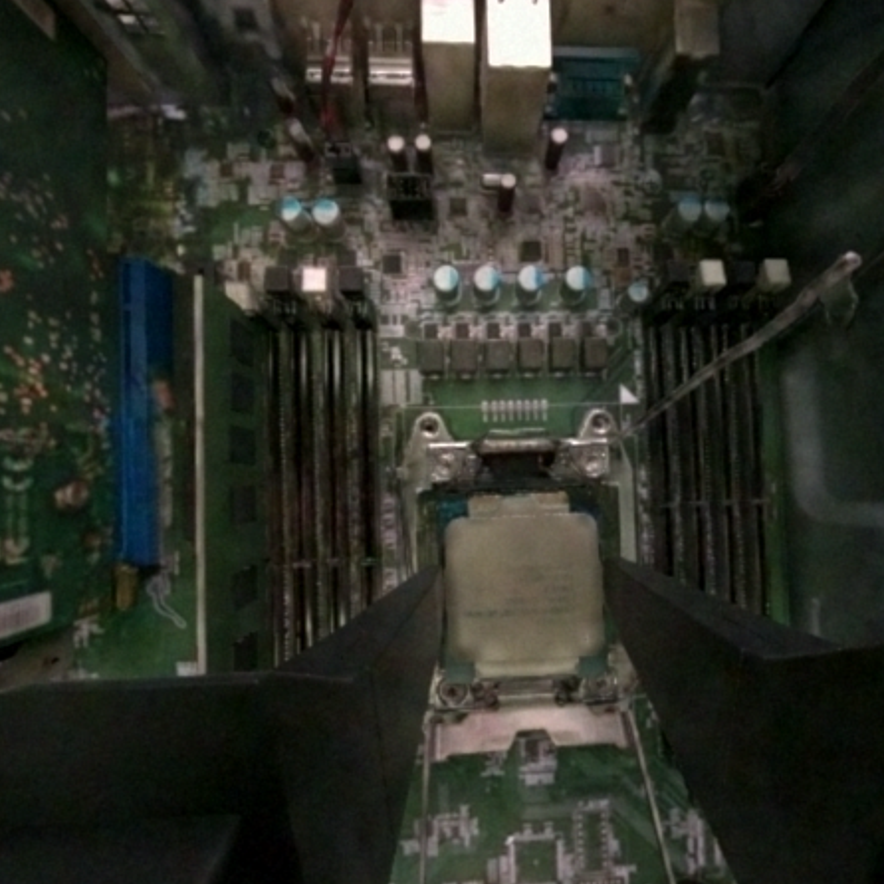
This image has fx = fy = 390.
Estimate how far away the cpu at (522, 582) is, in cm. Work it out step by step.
Actual size ≈ 5.2 cm
Edges: (518, 489), (527, 679)
Size in the image = √((527 − 518)² + (679 − 489)²) = 190 px
Distance from the camera = focal length × actual size ÷ size in the image = 390 × 5.2 ÷ 190 = 10.7 cm
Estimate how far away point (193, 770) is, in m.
0.036
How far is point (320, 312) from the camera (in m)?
0.115
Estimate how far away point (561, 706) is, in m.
0.118
